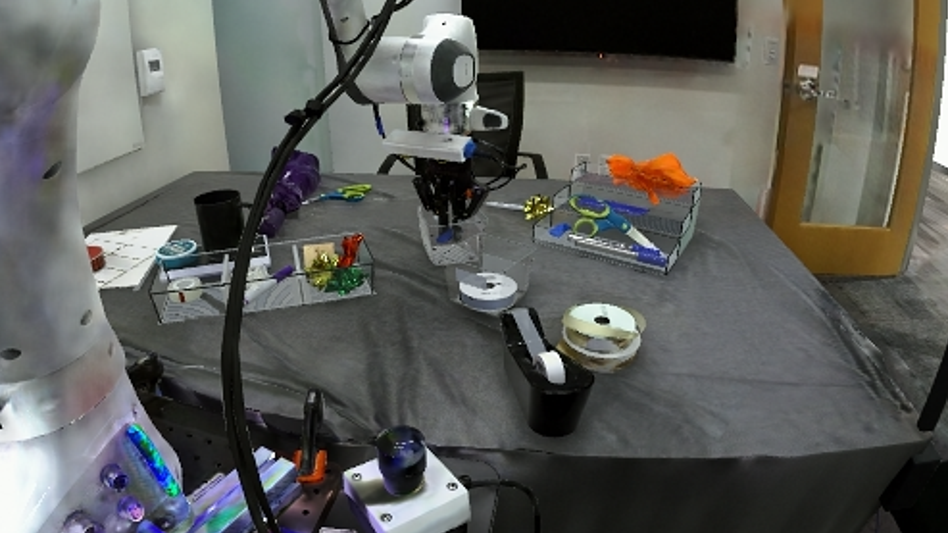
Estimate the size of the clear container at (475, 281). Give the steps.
Actual size: about 12.7 cm
Edges: (442, 263), (528, 285)
Size in pixels = sqrt((528 - 442)^2 + (285 - 263)^2) = 89 px
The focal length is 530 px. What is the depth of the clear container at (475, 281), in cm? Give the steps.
Distance from the camera = focal length * actual size / size in pixels = 530 * 12.7 / 89 = 75.6 cm
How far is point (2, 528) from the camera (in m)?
0.20
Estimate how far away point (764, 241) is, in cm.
87.4
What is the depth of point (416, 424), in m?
0.51
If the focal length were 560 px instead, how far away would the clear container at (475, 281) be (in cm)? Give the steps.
Distance from the camera = focal length * actual size / size in pixels = 560 * 12.7 / 89 = 79.9 cm
